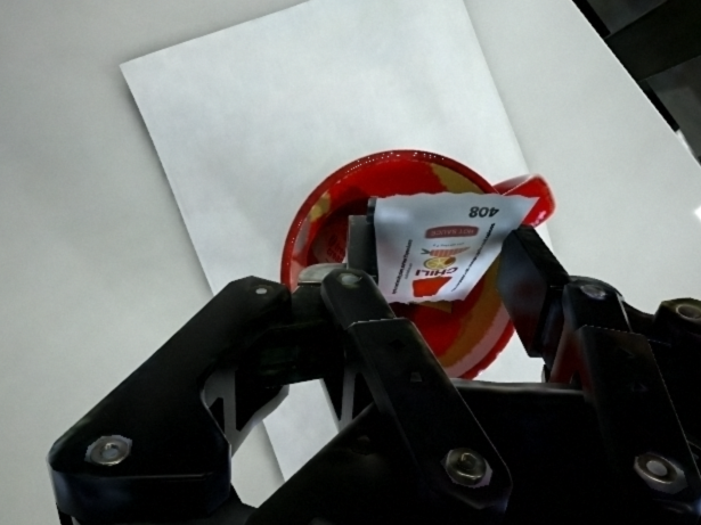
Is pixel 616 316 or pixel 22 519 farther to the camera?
pixel 22 519

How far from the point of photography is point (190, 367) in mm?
96

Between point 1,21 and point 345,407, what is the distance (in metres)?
0.302

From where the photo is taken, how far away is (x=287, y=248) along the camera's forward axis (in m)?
0.200

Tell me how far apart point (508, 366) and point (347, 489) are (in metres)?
0.263

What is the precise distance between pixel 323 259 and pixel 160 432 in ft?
0.617

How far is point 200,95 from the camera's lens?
300mm

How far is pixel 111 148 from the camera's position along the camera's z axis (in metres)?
0.307

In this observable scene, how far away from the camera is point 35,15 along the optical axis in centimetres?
29.9

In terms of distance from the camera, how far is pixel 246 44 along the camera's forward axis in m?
0.302

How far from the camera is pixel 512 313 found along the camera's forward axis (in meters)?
0.159

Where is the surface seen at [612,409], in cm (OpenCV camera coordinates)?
(3.9, 2.2, 8.6)

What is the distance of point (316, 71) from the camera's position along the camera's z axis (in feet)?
1.006

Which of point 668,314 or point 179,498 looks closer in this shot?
point 179,498

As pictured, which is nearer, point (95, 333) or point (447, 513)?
point (447, 513)

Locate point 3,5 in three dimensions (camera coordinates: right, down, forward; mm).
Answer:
(-180, -133, 298)

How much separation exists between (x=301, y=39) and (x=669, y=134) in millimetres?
209
